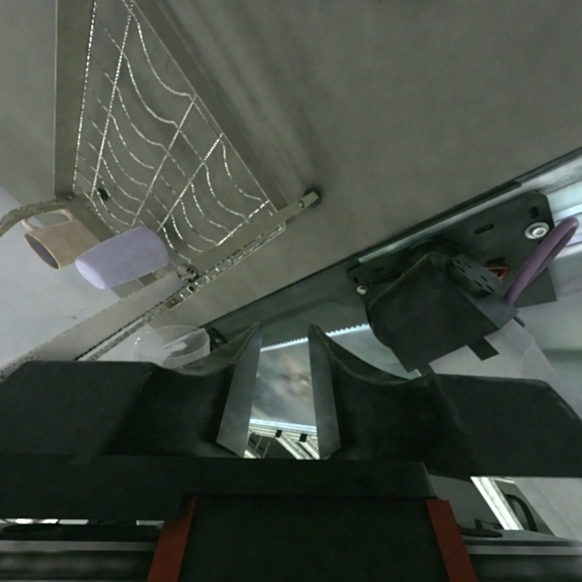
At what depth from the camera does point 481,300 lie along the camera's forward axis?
13.2 cm

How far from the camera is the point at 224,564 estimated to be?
0.020m

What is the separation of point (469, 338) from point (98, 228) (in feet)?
1.890

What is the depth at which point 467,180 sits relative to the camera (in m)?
0.202

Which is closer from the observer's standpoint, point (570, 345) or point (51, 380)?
point (51, 380)

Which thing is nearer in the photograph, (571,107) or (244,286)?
(571,107)

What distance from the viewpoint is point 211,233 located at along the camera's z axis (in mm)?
375

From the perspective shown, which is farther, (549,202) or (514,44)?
(549,202)

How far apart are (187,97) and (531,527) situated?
6.307 feet

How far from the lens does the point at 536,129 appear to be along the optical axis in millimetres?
169

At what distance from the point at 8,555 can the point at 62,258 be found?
0.627m

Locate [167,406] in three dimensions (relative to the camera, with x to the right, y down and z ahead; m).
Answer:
(-0.022, 0.020, 0.036)

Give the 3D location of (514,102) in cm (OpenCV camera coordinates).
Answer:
(18.2, -15.4, 16.6)

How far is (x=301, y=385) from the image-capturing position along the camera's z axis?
22.01 inches

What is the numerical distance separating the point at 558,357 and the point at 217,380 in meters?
0.424

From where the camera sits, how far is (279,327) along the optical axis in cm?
44.8

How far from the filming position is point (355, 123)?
21.1 centimetres

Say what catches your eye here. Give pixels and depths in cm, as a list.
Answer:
- silver metal dish rack (67, 142): 29.8 cm
- purple cup (112, 265): 30.3 cm
